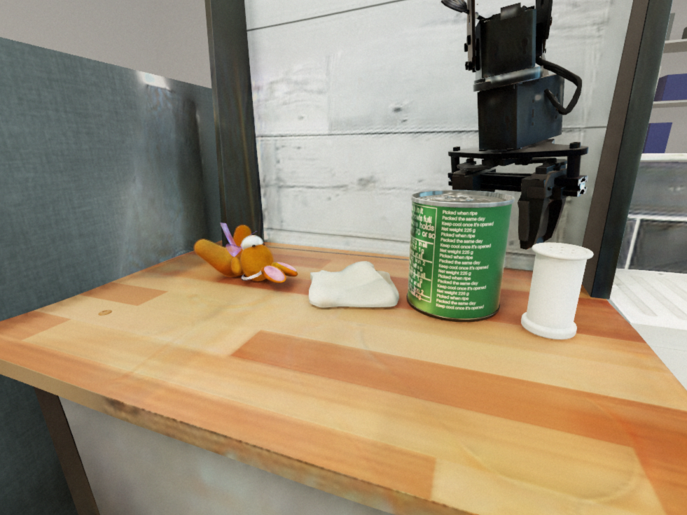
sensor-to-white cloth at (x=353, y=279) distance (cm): 29
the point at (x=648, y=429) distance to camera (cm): 14
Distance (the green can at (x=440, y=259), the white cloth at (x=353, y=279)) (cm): 9
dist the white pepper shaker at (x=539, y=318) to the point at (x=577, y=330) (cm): 3
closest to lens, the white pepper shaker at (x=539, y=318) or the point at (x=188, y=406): point at (x=188, y=406)
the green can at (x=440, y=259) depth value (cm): 22
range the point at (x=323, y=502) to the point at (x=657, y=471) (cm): 13
